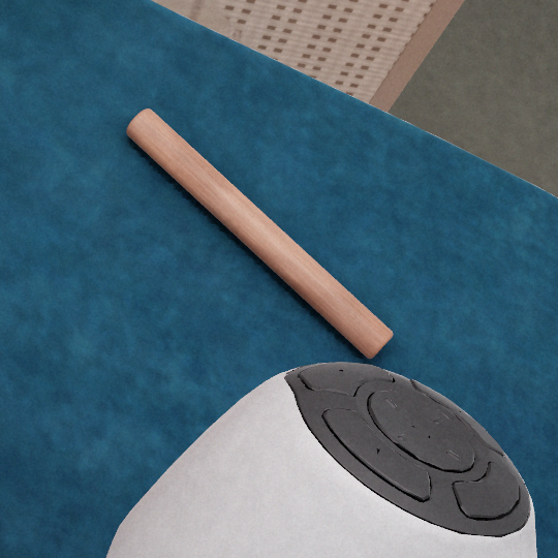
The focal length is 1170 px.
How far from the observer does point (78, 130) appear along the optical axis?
82.1cm

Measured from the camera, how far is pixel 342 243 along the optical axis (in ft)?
2.803

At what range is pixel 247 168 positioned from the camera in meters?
0.858

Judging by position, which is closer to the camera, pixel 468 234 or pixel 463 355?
pixel 463 355

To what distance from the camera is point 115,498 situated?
69.5 cm

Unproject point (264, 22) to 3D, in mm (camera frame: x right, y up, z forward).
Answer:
(-19, 325, 1478)

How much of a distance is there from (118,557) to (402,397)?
0.090m

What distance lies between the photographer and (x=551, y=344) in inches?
34.47

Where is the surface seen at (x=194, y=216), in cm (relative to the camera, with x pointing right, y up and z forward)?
(-5.9, 4.4, 82.0)

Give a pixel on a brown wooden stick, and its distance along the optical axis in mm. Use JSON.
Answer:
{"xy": [195, 165], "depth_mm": 810}

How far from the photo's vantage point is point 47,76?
32.91 inches

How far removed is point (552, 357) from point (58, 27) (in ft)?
1.439

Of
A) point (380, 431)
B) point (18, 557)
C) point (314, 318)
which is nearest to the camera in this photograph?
point (380, 431)

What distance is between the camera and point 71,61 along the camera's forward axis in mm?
851

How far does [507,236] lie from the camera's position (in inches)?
36.07

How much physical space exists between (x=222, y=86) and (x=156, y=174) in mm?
106

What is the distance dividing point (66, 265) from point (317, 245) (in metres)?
0.186

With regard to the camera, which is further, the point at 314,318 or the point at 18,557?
the point at 314,318
